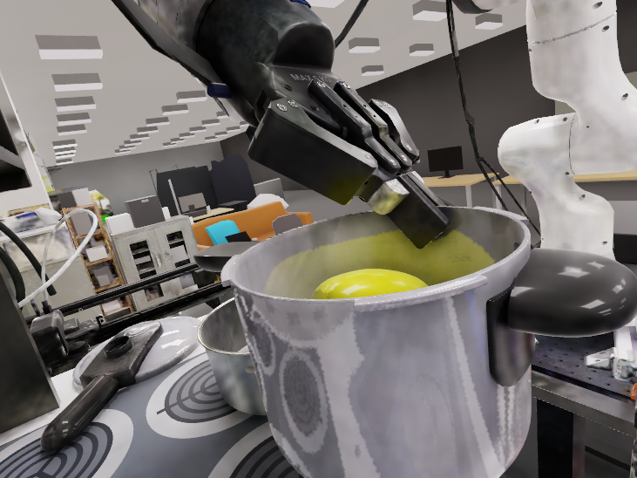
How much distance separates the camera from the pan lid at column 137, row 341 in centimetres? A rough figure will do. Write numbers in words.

Thirty-five centimetres

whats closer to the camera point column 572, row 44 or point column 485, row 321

Point column 485, row 321

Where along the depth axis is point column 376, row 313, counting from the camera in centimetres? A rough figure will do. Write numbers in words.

Nine centimetres

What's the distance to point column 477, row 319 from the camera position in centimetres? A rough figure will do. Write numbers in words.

Ten centimetres

